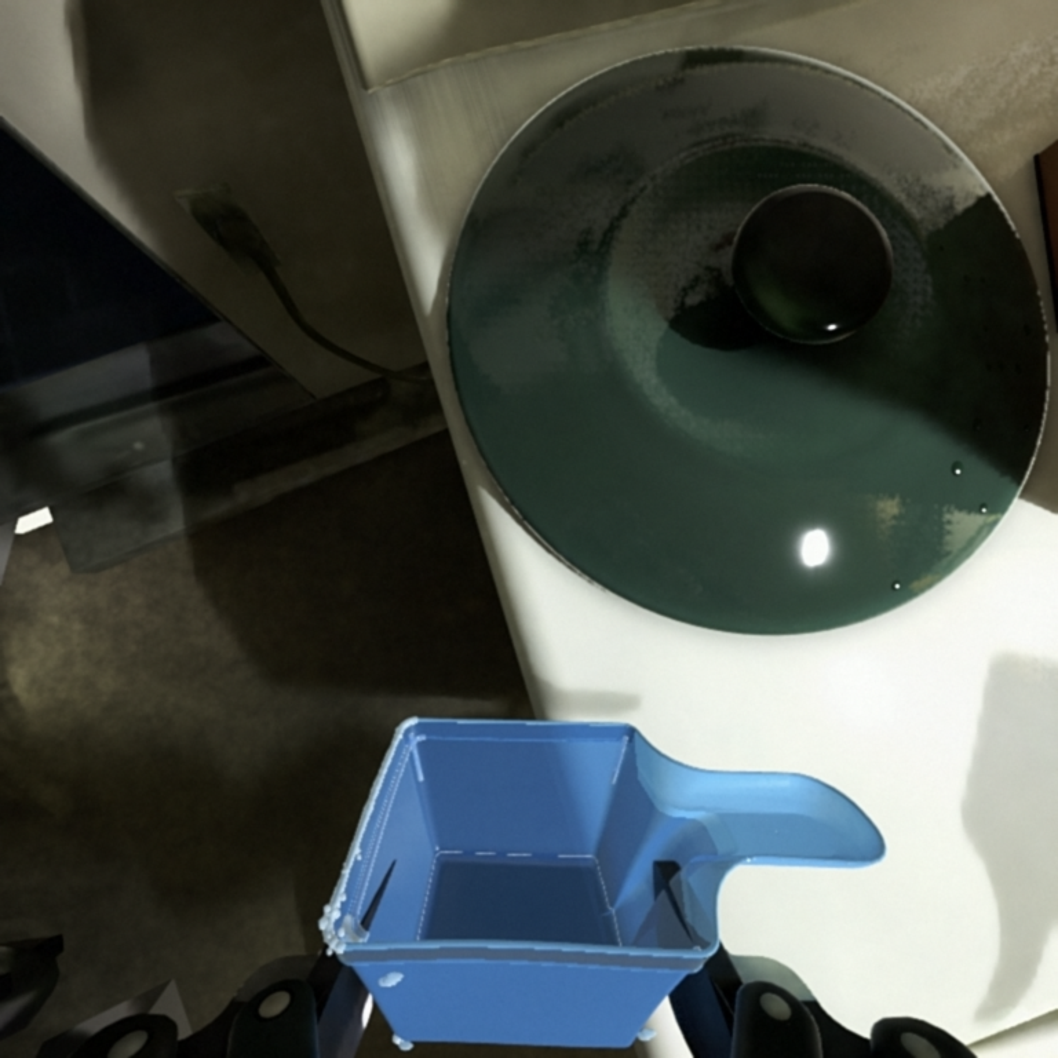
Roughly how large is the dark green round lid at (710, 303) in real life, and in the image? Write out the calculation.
Actual size: about 24.1 cm
Edges: (527, 121), (968, 561)
Apparent size = sqrt((968 - 527)^2 + (561 - 121)^2) = 623 px
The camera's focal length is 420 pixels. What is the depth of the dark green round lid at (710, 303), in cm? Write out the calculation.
Distance from the camera = focal length * actual size / apparent size = 420 * 24.1 / 623 = 16.2 cm
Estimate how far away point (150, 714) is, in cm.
102.3
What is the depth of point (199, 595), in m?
1.055
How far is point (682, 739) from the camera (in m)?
0.154
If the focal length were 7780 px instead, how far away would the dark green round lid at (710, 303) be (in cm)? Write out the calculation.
Distance from the camera = focal length * actual size / apparent size = 7780 * 24.1 / 623 = 301.0 cm
